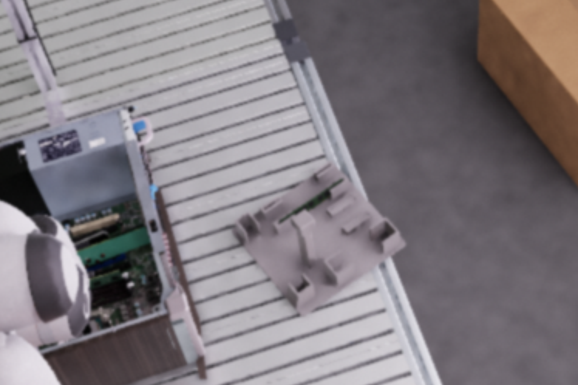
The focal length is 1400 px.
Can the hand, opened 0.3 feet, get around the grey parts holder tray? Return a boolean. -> false
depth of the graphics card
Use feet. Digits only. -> 7.6
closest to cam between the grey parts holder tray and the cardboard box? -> grey parts holder tray
